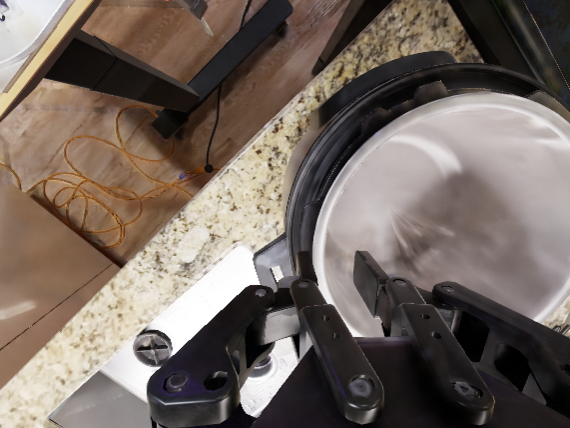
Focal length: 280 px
How far is it from the spot at pixel (422,356) over to the sink stopper at (145,349)?
68.8 centimeters
Need to know the nearer one: the sink stopper at (145,349) or the spot at pixel (285,236).
the spot at pixel (285,236)
Which sits in front relative to the camera, the spot at pixel (140,391) or the spot at pixel (30,204)?
the spot at pixel (140,391)
Camera distance of the spot at pixel (238,309)?
10.3 centimeters
Could you estimate how far the spot at pixel (257,271) is from the camera?
21.7 centimeters
How far is the spot at pixel (422,356) from where the picture was taken?
7.8 centimeters
Give the depth of the spot at pixel (343,38) relative to the camera.
64.3 centimeters
In three-dimensional space, how far apart are the spot at pixel (285,236) and the spot at pixel (30,204)?
132.9 centimeters
